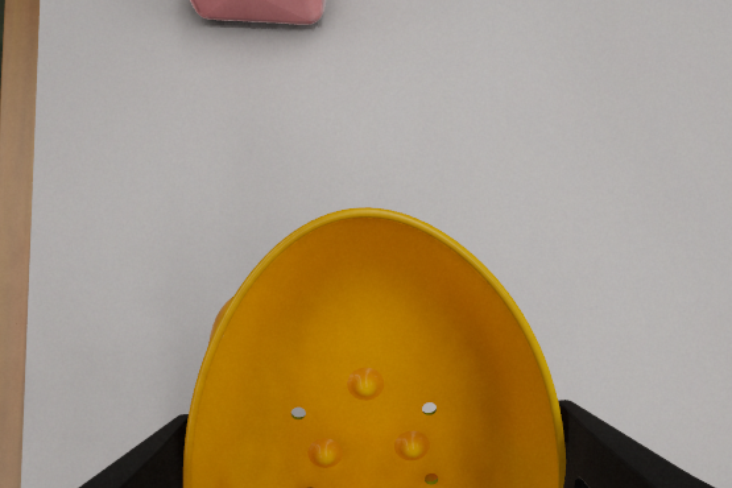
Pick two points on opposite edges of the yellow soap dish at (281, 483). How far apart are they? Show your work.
Actual size ~ 6.7 cm
Edge pixels: (188, 415), (560, 415)
Size in the image = 560 - 188 = 372 px
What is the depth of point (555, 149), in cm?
28.4
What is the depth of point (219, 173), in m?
0.30
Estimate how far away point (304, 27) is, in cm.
31.0
